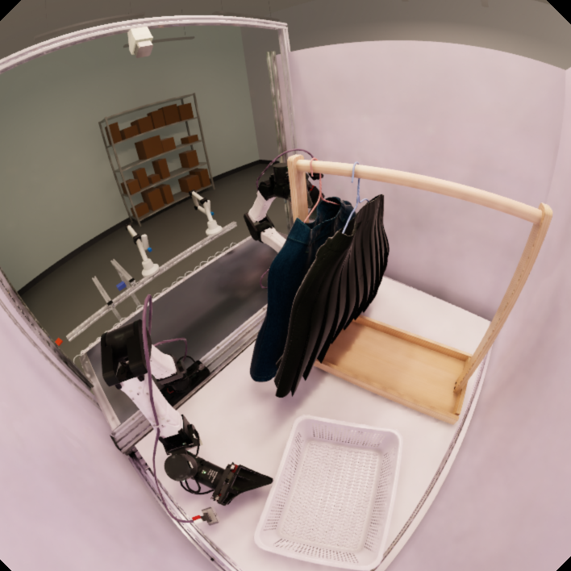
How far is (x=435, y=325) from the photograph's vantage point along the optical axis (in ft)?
2.856

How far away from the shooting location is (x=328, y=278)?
1.682ft

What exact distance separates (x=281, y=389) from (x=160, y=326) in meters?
0.684

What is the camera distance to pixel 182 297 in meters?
1.142

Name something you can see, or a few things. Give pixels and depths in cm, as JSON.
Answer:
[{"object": "wooden clothes rack", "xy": [417, 374], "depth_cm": 72.8}, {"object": "white plastic basket", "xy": [325, 522], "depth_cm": 45.0}, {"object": "black skirt", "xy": [343, 265], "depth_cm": 54.8}]

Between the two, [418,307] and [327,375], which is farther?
[418,307]

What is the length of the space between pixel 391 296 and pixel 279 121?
879mm

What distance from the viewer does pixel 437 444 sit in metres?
0.553

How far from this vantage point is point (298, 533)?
433mm

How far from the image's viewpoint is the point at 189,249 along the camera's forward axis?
156.1cm

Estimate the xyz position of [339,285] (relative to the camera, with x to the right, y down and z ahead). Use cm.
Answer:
(11.4, -0.1, 56.5)

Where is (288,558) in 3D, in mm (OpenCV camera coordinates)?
(8, 615, 385)

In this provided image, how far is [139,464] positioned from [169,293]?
0.762 m

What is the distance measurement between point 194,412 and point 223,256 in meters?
0.835

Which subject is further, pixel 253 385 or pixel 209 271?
pixel 209 271

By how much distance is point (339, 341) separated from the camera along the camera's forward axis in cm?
87.0

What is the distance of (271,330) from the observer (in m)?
0.604

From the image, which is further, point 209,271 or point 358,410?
point 209,271
